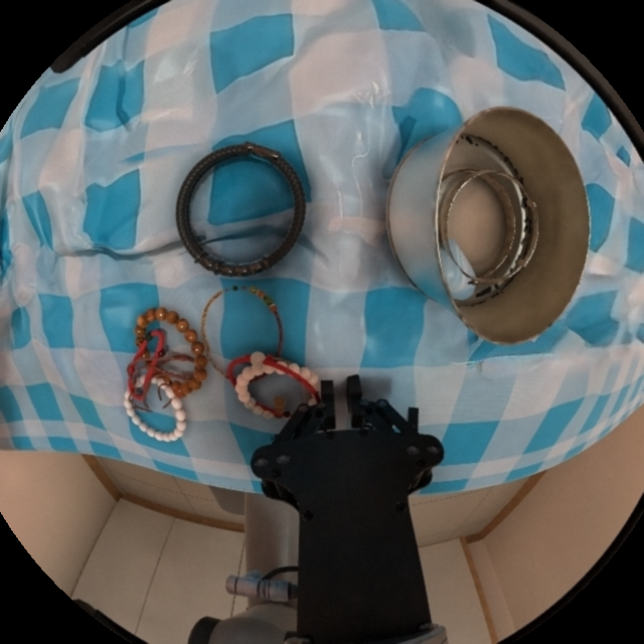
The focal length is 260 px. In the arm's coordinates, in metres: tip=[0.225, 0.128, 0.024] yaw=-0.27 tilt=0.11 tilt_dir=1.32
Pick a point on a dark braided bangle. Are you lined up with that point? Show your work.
Dark braided bangle: at (296, 224)
Spot straight below the gripper: (335, 349)
Error right in the image ~ -0.020 m
Error up in the image ~ 0.102 m
Image right, in the arm's axes = (cos(yaw), sin(yaw)) = (cos(-0.27), sin(-0.27)) = (0.964, -0.267)
Image up, in the arm's axes = (-sin(yaw), cos(yaw)) = (0.267, 0.964)
Move = error right * image right + error up * image up = -0.020 * (0.964, -0.267) + 0.102 * (0.267, 0.964) = (0.008, 0.104) m
Target = tip + move = (0.225, 0.128) + (0.008, 0.104) = (0.233, 0.232) m
Length of the move = sqrt(0.008**2 + 0.104**2) = 0.104 m
Lined up (within 0.02 m)? 0.104 >= 0.02, so no
